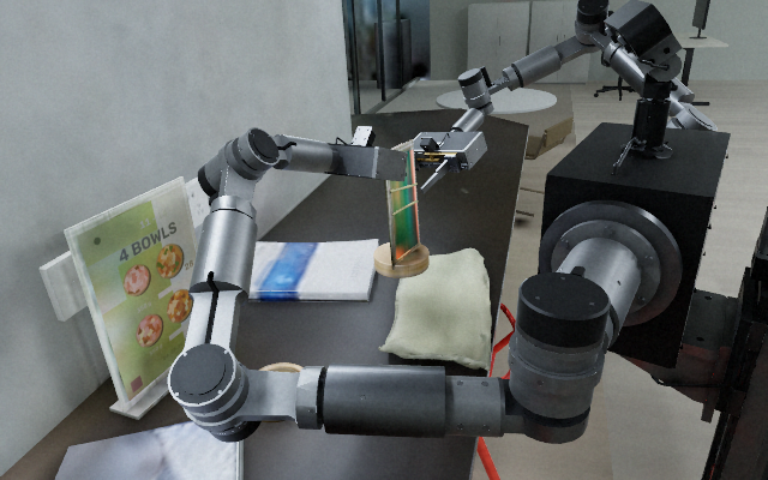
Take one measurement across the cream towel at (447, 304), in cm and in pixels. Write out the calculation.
Actual size ~ 18.5 cm
Endpoints: (396, 296), (490, 311)
Apparent size = sqrt((490 - 396)**2 + (311 - 296)**2) = 95 px
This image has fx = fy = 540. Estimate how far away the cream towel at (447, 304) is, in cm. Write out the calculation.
Distance = focal length * actual size / apparent size = 540 * 18.5 / 95 = 105.2 cm
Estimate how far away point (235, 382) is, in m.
0.49
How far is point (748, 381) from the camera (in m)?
0.70
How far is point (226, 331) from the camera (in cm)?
51.8
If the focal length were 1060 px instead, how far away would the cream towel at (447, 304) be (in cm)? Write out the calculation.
Distance = focal length * actual size / apparent size = 1060 * 18.5 / 95 = 206.4 cm
